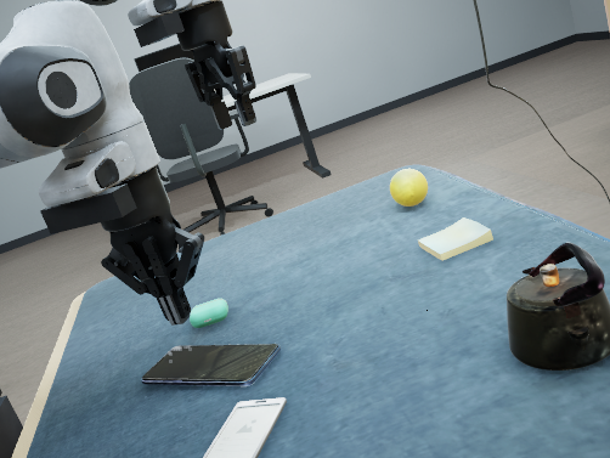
farther from viewpoint the white rounded rectangular slab at (244, 423) vs the yellow ball at (411, 193) ... The yellow ball
camera proximity the surface at (479, 324) vs the black kettle at (552, 345) ... The black kettle at (552, 345)
closer: the black smartphone at (202, 372) or the surface at (314, 263) ... The black smartphone at (202, 372)
viewer distance to the surface at (404, 210) ... 1069 millimeters
depth at the surface at (213, 318) ... 871 millimeters
distance from the yellow ball at (411, 193) to the black smartphone at (202, 372) ... 474 millimeters
